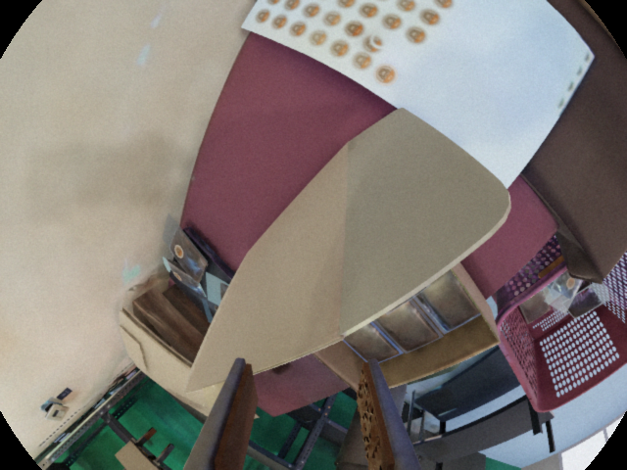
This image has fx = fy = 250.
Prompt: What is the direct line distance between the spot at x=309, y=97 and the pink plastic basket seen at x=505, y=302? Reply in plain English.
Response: Measured in 3D, the distance from the spot at x=309, y=97 to the pink plastic basket seen at x=505, y=302 is 22 in.

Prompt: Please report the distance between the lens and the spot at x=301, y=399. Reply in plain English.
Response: The photo places the spot at x=301, y=399 at a depth of 28 in.

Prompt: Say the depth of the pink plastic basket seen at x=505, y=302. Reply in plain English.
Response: In camera coordinates, the pink plastic basket seen at x=505, y=302 has a depth of 16 in.

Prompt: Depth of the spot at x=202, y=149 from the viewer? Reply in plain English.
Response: The spot at x=202, y=149 appears at a camera distance of 19 in.

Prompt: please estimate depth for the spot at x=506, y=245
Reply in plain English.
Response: The spot at x=506, y=245 lies at roughly 13 in from the camera.

